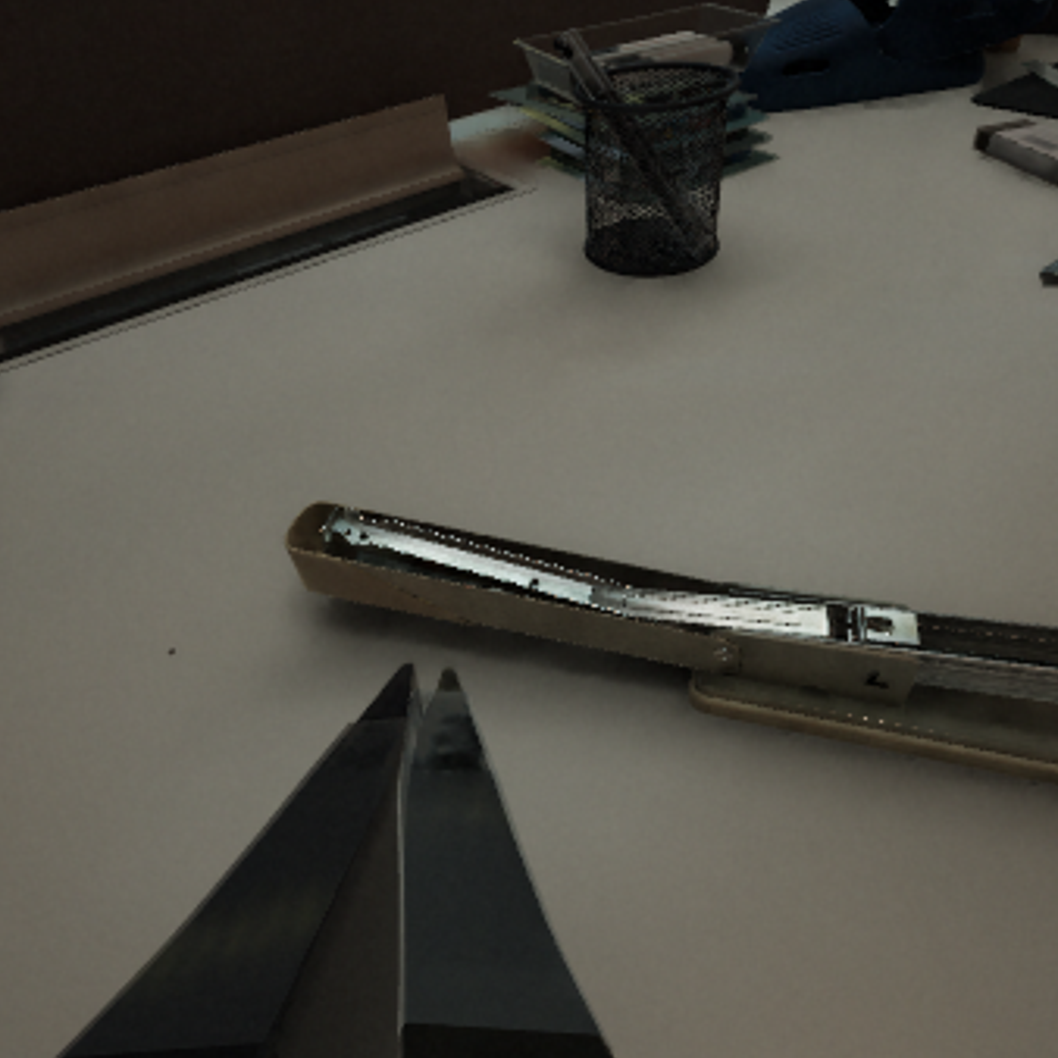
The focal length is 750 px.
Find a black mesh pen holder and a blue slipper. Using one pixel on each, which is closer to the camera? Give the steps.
Black mesh pen holder: at (640, 261), depth ≈ 44.8 cm
Blue slipper: at (940, 29), depth ≈ 64.0 cm
Compare the depths: 44.8 < 64.0
Closer to the camera: black mesh pen holder
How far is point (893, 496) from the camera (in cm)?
29.5
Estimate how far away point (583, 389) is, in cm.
37.0
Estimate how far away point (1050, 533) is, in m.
0.273
